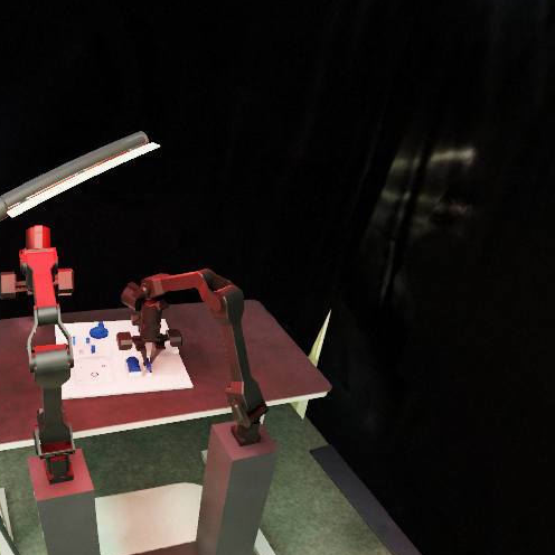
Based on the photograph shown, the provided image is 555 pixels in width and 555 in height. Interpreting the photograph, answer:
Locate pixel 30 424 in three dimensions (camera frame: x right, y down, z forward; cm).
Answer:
(-64.5, 34.7, 120.0)

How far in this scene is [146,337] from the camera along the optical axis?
1.417m

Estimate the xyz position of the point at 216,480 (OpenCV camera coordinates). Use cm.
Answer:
(-17.8, 55.2, 134.9)

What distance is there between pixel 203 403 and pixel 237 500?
0.290 meters

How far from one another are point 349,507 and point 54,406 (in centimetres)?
172.9

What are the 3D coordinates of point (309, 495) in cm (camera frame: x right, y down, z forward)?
(13.9, 101.8, 228.3)

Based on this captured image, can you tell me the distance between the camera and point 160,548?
5.064 ft

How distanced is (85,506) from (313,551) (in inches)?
49.80

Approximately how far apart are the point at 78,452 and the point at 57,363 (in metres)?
0.411

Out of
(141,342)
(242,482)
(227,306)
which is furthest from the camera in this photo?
(141,342)

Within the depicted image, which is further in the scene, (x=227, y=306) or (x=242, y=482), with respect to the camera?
(x=242, y=482)

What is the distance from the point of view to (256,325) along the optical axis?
189.0 cm

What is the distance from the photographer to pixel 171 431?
8.211ft

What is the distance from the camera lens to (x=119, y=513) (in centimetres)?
164.6

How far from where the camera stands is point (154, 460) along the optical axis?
229.6cm

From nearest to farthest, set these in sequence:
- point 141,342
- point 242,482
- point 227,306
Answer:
point 227,306, point 242,482, point 141,342

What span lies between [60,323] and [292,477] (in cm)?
178.7

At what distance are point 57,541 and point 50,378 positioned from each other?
50.3 centimetres

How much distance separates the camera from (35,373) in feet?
2.774

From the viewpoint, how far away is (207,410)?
1.402 metres

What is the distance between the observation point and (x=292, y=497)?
225.1 cm
